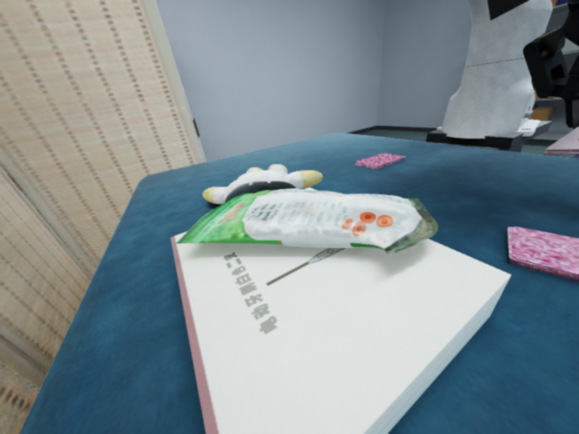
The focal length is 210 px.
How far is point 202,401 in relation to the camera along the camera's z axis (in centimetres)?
8.9

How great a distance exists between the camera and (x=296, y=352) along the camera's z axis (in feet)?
0.334

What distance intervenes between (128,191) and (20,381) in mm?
508

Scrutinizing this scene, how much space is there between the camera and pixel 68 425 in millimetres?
120

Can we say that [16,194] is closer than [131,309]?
No

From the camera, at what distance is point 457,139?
507 millimetres

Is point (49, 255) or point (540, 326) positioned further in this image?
point (49, 255)

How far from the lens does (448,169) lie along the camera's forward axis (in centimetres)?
37.5

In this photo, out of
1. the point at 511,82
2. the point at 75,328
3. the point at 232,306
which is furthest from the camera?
the point at 511,82

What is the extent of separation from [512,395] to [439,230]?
15.2 centimetres

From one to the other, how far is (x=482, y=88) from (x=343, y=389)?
61.9cm

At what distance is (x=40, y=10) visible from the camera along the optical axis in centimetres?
45.9

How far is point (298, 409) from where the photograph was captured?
0.273 ft

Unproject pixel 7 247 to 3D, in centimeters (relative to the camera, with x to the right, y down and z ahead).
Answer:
(-51.1, 5.5, 38.7)

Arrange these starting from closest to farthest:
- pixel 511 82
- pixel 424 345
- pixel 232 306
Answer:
pixel 424 345, pixel 232 306, pixel 511 82

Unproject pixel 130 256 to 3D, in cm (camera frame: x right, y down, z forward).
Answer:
(-19.4, 4.8, 26.1)

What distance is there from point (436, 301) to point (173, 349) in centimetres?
17.3

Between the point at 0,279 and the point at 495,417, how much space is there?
586 millimetres

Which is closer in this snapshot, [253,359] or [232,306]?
[253,359]

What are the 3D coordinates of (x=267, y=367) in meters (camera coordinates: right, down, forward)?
(-0.010, 0.069, 0.098)

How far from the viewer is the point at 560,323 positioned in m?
0.135

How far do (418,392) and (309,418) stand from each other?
0.198 ft

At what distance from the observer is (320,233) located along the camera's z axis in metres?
0.146
